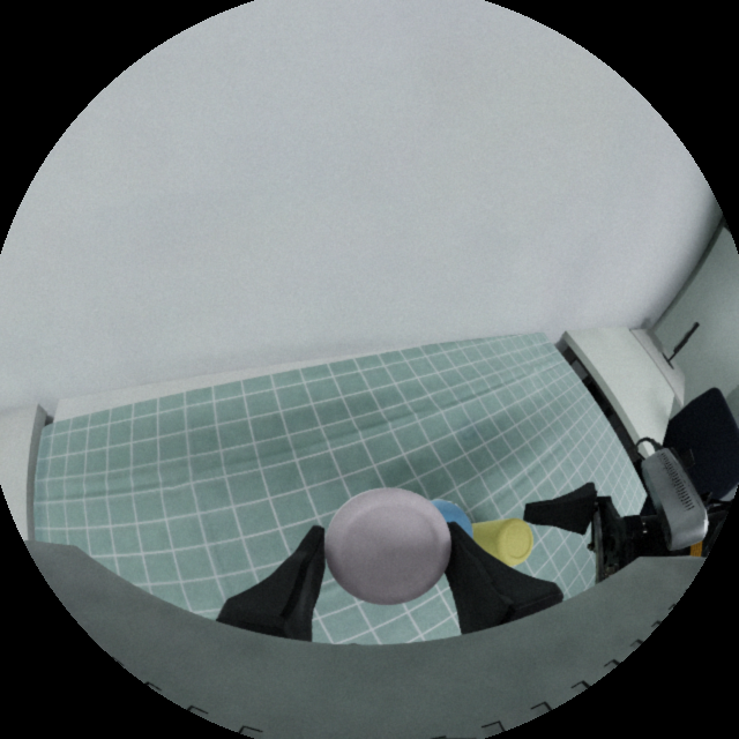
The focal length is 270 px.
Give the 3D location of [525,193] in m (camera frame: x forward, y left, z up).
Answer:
(0.294, -0.238, 0.268)

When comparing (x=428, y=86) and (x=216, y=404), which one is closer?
(x=428, y=86)

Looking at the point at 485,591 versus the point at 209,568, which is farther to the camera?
the point at 209,568

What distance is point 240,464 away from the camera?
28.9cm

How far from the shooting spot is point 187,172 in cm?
15.6

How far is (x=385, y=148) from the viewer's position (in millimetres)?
208

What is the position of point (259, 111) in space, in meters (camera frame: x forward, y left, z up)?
(0.139, 0.096, 0.225)

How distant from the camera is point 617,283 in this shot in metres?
0.666

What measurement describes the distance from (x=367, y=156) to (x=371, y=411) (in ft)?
1.093

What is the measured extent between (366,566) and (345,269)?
12.25 inches

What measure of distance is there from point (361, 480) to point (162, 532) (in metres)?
0.268

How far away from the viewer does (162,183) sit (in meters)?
0.150

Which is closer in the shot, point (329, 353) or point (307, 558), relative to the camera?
point (307, 558)

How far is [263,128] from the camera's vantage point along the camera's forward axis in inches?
6.10

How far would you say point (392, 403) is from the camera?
410 mm

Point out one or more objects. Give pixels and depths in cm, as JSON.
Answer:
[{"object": "pink cup", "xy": [368, 565], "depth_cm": 9.2}]

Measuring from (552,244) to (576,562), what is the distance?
1.949ft

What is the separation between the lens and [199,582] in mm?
184
